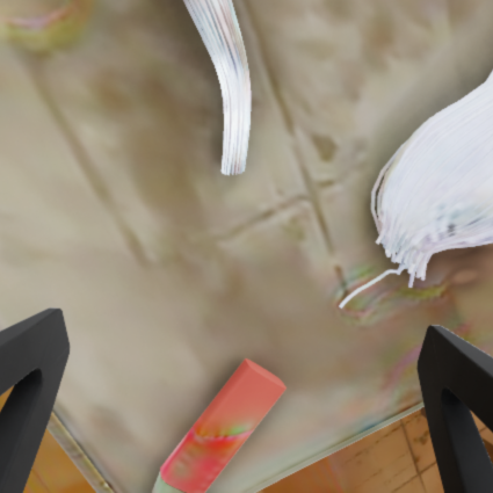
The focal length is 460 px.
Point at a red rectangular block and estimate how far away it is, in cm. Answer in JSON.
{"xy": [195, 456], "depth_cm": 21.2}
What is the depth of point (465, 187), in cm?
20.2
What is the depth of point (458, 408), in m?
0.100
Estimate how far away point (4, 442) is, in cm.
9.4
